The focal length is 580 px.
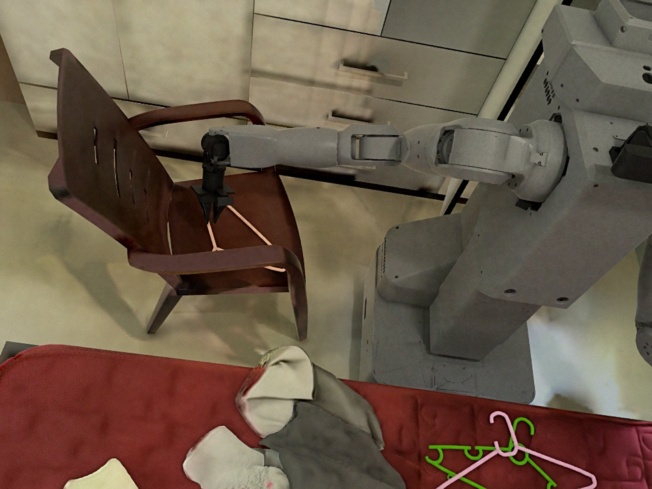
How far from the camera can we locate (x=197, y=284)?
1.60 metres

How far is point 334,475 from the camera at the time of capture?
3.820 feet

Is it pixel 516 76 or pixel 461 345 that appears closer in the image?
pixel 516 76

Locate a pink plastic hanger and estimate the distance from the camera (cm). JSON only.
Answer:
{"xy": [448, 483], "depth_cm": 129.1}

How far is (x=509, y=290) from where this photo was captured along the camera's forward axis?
1.39 m

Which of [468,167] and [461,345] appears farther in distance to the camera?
[461,345]

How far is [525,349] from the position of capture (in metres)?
1.79

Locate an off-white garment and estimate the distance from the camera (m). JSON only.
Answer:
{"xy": [260, 407], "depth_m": 1.303}

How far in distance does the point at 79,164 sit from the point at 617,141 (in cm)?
104.9

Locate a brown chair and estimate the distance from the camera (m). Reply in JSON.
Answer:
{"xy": [179, 273], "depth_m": 1.354}

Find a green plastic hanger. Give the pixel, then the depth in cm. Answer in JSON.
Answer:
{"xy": [433, 462], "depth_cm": 131.7}

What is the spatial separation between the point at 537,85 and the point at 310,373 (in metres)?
0.81

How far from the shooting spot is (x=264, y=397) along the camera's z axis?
1307 mm

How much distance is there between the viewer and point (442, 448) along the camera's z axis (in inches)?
52.79

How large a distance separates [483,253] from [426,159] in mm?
291

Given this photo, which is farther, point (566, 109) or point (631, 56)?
point (566, 109)

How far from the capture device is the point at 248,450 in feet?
4.14

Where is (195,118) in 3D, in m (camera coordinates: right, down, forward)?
(-0.364, -0.352, 1.614)

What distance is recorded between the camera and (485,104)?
1913 millimetres

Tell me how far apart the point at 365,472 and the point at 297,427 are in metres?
0.18

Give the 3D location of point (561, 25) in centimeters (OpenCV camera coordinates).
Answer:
(42.2, -39.2, 103.5)
